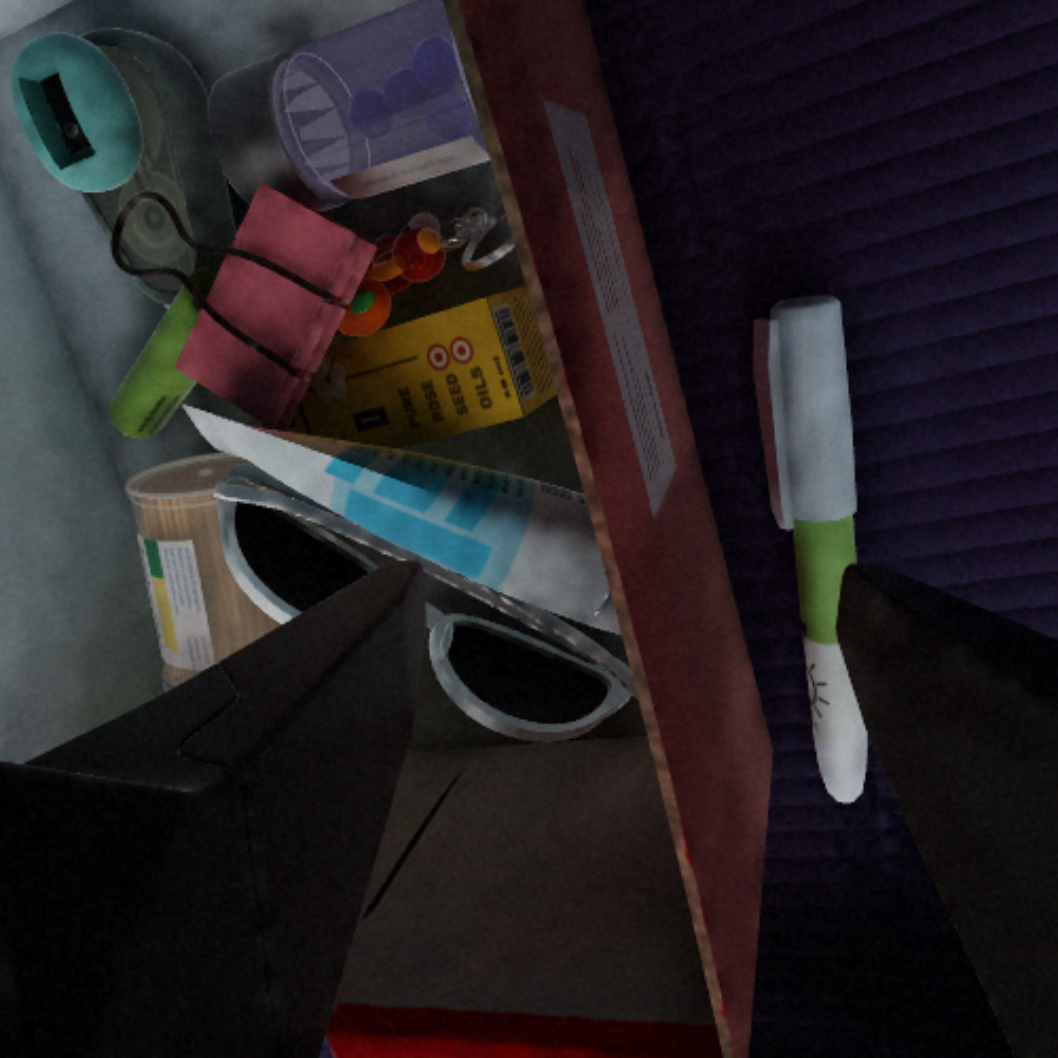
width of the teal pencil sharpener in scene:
2.9 centimeters
